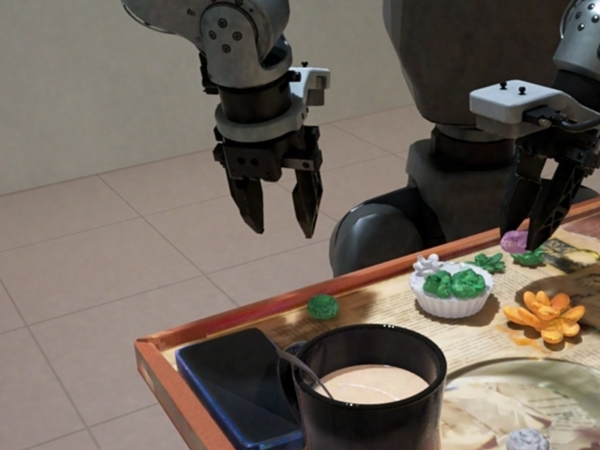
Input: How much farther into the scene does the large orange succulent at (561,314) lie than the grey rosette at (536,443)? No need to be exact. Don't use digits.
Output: fourteen centimetres
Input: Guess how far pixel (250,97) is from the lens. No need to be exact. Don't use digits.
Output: sixty-one centimetres
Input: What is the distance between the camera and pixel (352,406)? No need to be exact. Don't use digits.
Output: forty-seven centimetres
